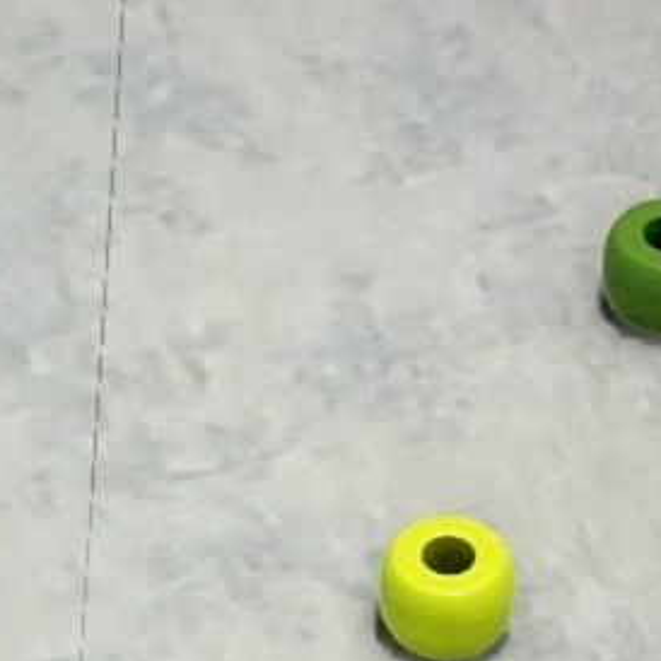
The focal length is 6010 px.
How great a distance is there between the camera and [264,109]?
54.51 inches

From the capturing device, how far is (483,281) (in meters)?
1.344

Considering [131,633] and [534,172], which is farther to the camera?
[534,172]

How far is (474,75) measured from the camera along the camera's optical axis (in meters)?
1.394

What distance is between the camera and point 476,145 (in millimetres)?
1377

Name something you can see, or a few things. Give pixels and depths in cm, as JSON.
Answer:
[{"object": "green bead", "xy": [652, 271], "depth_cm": 131.9}, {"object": "yellow bead", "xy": [430, 606], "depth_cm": 124.8}]

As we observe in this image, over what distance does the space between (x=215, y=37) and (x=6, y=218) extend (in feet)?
0.256

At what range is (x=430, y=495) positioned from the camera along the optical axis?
1295 millimetres

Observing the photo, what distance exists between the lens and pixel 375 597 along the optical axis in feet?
4.178

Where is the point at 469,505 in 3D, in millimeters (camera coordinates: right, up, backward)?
(30, -38, -1294)

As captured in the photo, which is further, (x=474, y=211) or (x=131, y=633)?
(x=474, y=211)

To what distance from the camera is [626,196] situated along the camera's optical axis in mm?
1365

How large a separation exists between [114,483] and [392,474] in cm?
6.0

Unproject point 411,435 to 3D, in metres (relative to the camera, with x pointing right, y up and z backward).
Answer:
(0.018, -0.023, -1.309)

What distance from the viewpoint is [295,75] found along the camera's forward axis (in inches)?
54.85

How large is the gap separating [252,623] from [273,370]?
0.251ft

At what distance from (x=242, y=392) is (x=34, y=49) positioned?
0.123m
